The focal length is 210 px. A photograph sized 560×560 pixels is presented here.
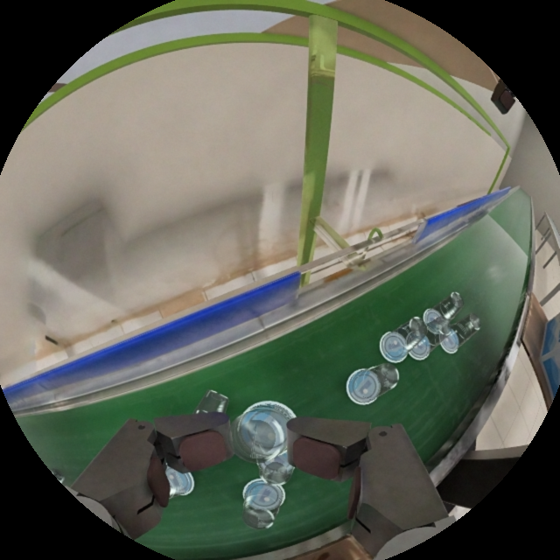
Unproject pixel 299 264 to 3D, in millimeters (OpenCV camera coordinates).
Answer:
(64, -50, 667)

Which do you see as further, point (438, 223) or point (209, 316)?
point (438, 223)

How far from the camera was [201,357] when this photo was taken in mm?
306

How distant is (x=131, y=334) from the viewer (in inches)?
8.91

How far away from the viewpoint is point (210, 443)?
9.6 centimetres

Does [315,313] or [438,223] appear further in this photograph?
[438,223]

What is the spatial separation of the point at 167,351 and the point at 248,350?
0.451ft

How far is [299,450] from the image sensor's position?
0.093 meters

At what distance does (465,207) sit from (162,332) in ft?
2.944

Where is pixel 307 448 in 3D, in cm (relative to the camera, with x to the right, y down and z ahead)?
(1.6, 9.7, 9.1)

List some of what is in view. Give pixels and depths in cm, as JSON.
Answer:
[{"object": "green post", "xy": [322, 90], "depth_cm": 27.0}, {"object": "steel belt rail", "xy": [462, 425], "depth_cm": 20.5}, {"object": "clear water cup", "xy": [257, 444], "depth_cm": 10.1}, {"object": "blue guard rail", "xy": [275, 291], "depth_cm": 29.7}]

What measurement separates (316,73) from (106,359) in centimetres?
60.1

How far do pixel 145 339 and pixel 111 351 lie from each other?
0.063m

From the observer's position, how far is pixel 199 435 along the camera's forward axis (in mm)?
93

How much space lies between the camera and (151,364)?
0.281m

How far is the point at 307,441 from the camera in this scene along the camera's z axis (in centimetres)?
9.1

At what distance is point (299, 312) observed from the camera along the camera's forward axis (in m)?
0.351

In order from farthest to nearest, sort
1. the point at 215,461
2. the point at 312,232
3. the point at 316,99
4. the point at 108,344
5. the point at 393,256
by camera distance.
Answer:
the point at 312,232, the point at 393,256, the point at 316,99, the point at 108,344, the point at 215,461
